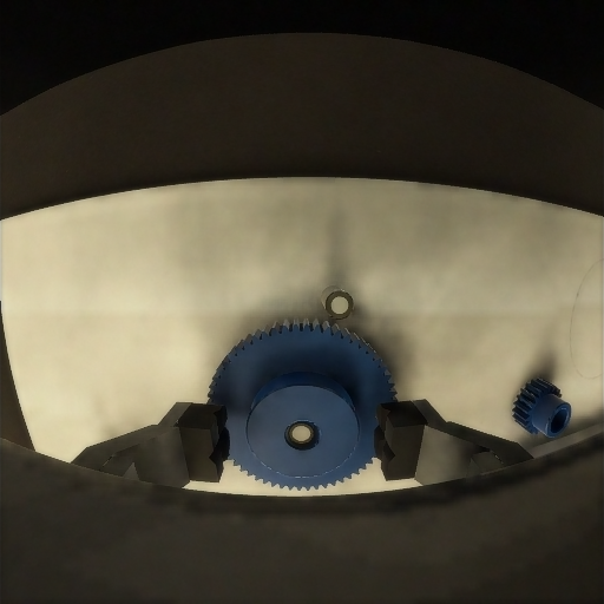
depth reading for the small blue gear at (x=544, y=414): 8.8 cm.
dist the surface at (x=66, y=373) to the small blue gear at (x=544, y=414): 19.4 cm.
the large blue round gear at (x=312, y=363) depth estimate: 9.1 cm.
